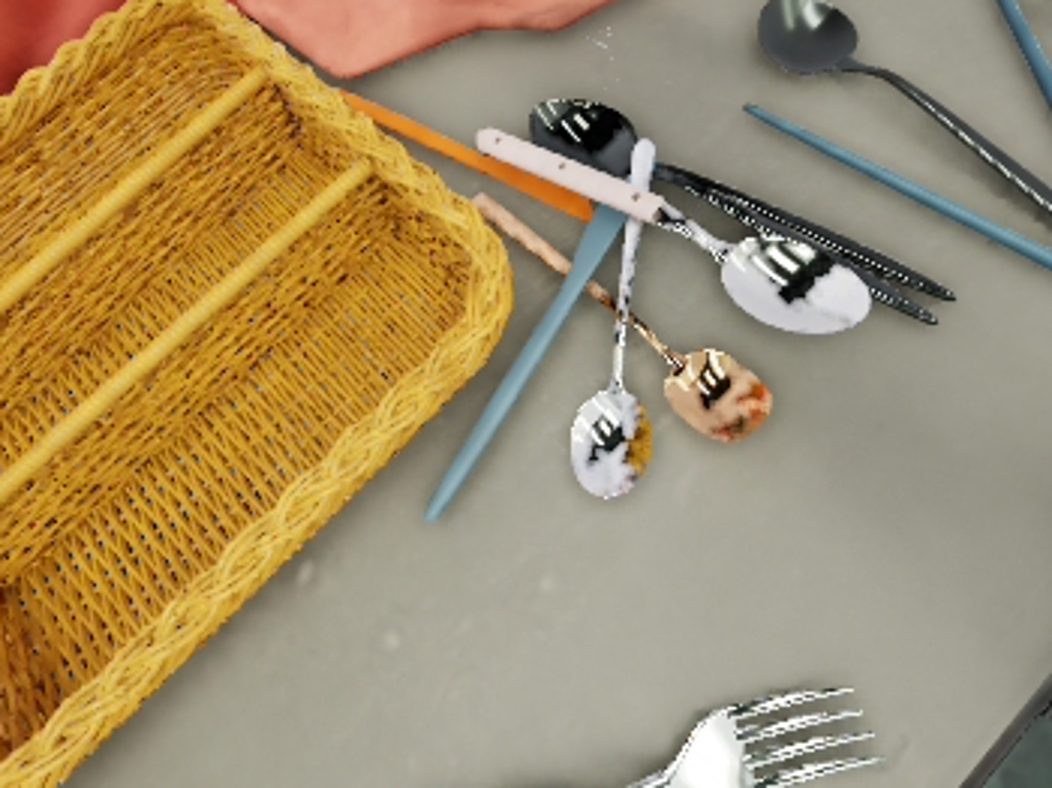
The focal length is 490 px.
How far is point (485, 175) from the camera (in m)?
0.270
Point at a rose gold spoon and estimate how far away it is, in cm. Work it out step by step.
Position in the image: (719, 413)
Edge pixels: (671, 405), (708, 349)
Apparent size = √((708 - 671)² + (405 - 349)²) = 67 px
Real size ≈ 2.9 cm
Depth = focal length × real size / apparent size = 490 × 2.9 / 67 = 21.2 cm
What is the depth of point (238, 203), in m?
0.282
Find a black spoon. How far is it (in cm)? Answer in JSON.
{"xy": [804, 19], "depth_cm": 26.2}
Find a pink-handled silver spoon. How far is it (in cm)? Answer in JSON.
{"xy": [785, 287], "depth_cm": 21.3}
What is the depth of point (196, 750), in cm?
20.1
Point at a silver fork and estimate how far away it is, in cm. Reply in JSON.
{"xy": [707, 753], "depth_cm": 17.0}
